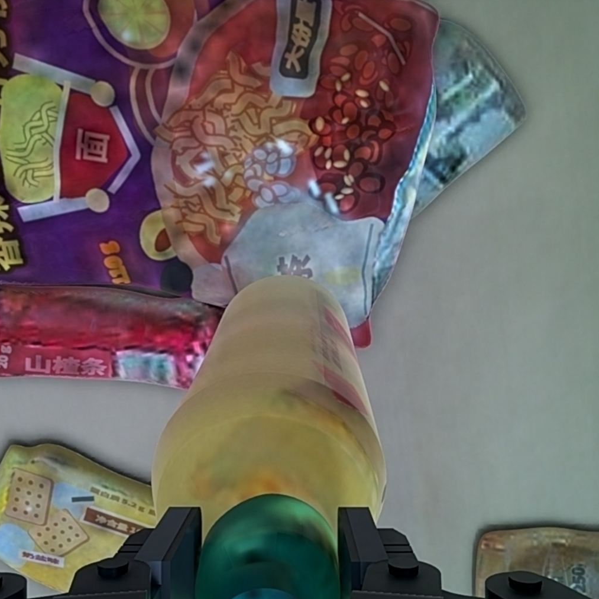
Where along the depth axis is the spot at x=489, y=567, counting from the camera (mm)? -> In this image, the depth of the spot at x=489, y=567 is roughly 505 mm.
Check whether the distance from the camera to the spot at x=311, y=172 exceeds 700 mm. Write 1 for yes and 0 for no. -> 0
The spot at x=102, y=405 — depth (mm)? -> The spot at x=102, y=405 lies at roughly 485 mm from the camera.
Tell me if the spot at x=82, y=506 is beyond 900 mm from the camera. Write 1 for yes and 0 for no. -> 0
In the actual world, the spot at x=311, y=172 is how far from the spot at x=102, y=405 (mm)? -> Going straight from the spot at x=311, y=172 to the spot at x=102, y=405 covers 218 mm.
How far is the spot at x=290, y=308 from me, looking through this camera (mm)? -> The camera's distance to the spot at x=290, y=308 comes out to 272 mm.
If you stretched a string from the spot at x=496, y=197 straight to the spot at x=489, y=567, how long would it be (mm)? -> Measured in 3D, the distance from the spot at x=496, y=197 to the spot at x=489, y=567 is 262 mm.
